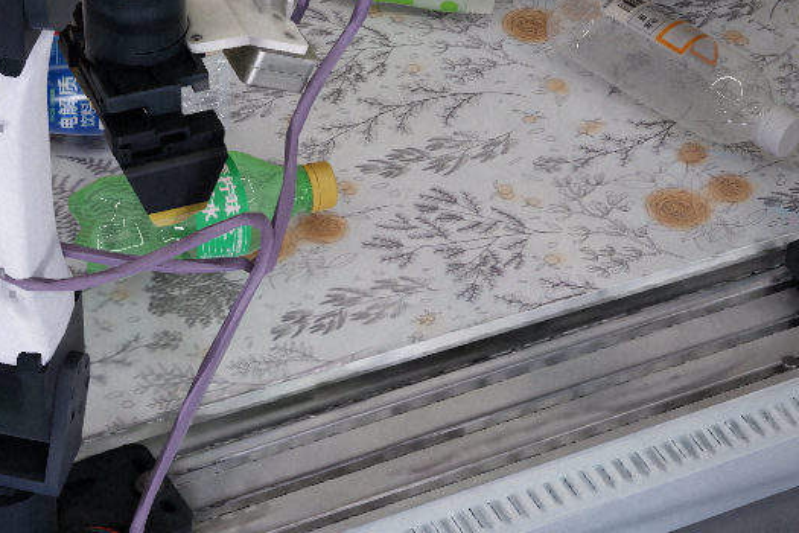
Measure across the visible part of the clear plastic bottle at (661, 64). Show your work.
Real size ≈ 5.8 cm
Edge pixels: (639, 101), (687, 23)
Apparent size = √((687 − 639)² + (101 − 23)²) = 92 px
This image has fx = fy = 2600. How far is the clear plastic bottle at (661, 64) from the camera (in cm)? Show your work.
Depth = focal length × real size / apparent size = 2600 × 5.8 / 92 = 163.9 cm
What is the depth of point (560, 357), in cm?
153.1
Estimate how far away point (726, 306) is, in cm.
157.1
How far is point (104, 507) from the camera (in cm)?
137.7
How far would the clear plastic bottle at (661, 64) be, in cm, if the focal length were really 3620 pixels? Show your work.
Depth = focal length × real size / apparent size = 3620 × 5.8 / 92 = 228.2 cm
